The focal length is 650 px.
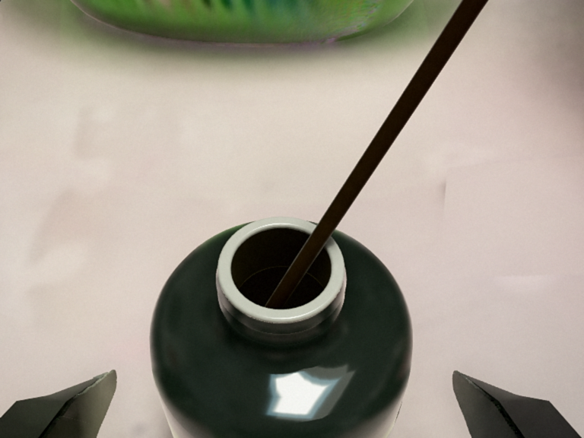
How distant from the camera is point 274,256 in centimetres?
14.0

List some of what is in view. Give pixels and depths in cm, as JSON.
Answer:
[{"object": "dark brown wire", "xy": [344, 201], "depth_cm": 12.0}]

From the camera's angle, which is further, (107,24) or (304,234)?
(107,24)

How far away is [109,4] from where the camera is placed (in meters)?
0.32

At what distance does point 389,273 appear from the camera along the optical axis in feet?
0.49

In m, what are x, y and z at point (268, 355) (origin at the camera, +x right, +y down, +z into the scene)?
(-0.005, 0.027, 0.129)

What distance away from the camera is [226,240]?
0.15m

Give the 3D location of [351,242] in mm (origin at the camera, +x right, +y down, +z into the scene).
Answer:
(14, 5, 152)

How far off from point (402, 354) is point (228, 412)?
0.04 metres

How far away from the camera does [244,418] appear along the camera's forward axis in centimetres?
12.5

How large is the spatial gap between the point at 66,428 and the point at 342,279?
6.5cm

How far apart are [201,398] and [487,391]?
0.06 meters

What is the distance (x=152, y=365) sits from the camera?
0.452ft

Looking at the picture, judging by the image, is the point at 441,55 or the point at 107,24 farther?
the point at 107,24

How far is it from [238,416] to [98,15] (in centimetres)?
26.5

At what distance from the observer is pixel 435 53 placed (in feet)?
0.34

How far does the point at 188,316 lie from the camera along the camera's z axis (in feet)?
0.45

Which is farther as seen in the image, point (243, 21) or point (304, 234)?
point (243, 21)
